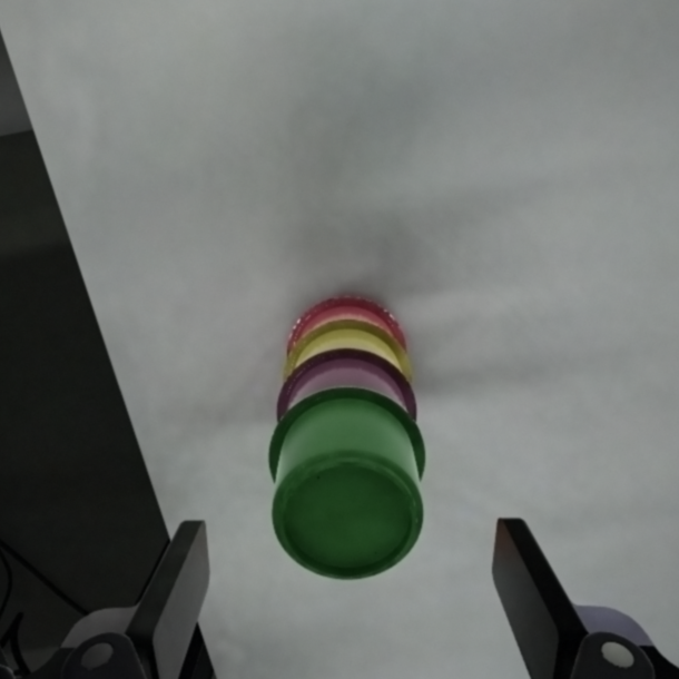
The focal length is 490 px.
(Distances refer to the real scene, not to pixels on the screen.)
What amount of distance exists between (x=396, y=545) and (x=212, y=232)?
193 millimetres

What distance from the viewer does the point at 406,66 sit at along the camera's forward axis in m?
0.245

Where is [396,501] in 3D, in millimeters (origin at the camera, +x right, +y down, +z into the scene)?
(16, 46, 141)

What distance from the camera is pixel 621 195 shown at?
10.28 inches

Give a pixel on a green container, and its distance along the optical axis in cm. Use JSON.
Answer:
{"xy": [364, 529], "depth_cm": 14.3}

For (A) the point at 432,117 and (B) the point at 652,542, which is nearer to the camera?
(A) the point at 432,117

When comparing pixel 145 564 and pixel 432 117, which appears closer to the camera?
pixel 432 117

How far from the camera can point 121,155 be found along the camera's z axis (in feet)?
0.850

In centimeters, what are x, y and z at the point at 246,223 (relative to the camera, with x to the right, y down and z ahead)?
(-5.0, -6.3, 26.8)

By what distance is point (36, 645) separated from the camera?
114.5 centimetres

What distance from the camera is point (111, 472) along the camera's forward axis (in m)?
1.012

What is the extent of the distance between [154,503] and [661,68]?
1.071 meters

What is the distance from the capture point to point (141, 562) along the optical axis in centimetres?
107.5

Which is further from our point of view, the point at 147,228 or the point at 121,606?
the point at 121,606

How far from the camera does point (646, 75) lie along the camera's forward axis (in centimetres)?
24.5

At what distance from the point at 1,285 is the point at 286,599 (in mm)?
855

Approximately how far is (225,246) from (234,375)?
7.6 centimetres

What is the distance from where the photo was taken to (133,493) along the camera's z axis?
3.365 feet
